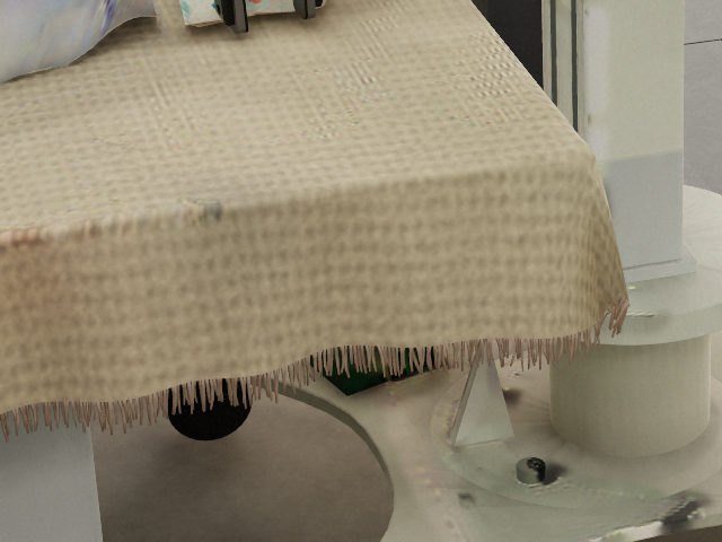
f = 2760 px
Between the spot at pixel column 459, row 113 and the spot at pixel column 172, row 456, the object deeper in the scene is the spot at pixel column 172, row 456.
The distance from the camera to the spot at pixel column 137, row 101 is 1.56 meters.
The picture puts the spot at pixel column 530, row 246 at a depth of 1.48 meters.
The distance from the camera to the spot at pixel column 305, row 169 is 1.47 meters.
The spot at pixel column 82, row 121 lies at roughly 1.54 meters from the camera.
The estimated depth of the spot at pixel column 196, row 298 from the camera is 1.46 meters.
